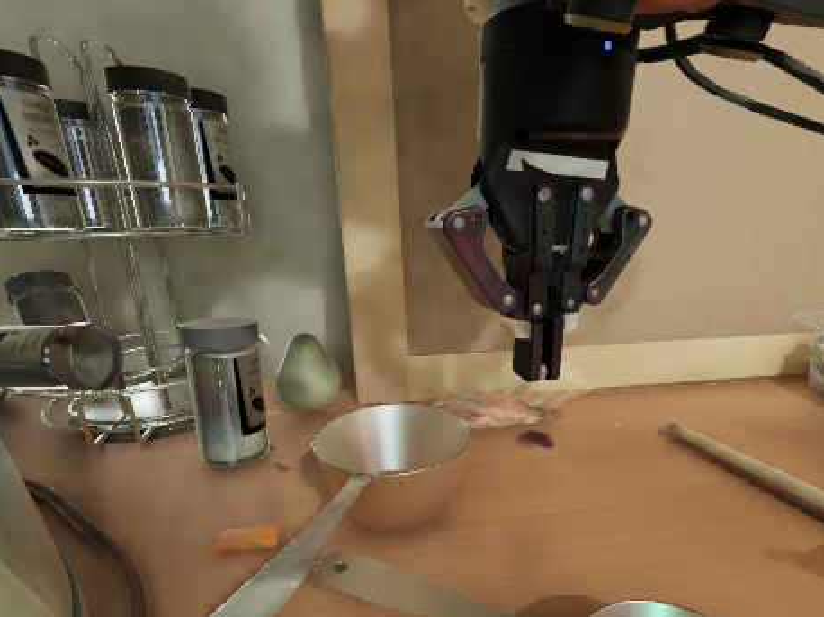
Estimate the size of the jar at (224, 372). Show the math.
Actual span ≈ 9.4 cm
Opposite edges: (217, 318), (236, 465)
Apparent span = √((236 − 217)² + (465 − 318)²) = 148 px
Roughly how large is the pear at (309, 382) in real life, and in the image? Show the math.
Actual span ≈ 5.4 cm
Opposite edges: (286, 350), (326, 406)
Apparent span = √((326 − 286)² + (406 − 350)²) = 69 px
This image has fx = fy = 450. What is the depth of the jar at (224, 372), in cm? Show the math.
Distance from the camera = focal length × actual span / apparent span = 450 × 9.4 / 148 = 28.6 cm
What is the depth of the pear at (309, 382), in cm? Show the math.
Distance from the camera = focal length × actual span / apparent span = 450 × 5.4 / 69 = 35.2 cm
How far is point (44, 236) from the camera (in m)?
0.263
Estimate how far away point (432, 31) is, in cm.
32.4
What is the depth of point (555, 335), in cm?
25.7
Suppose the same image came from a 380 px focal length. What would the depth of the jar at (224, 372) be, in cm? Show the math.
Distance from the camera = focal length × actual span / apparent span = 380 × 9.4 / 148 = 24.1 cm
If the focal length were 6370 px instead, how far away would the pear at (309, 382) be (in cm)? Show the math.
Distance from the camera = focal length × actual span / apparent span = 6370 × 5.4 / 69 = 498.5 cm
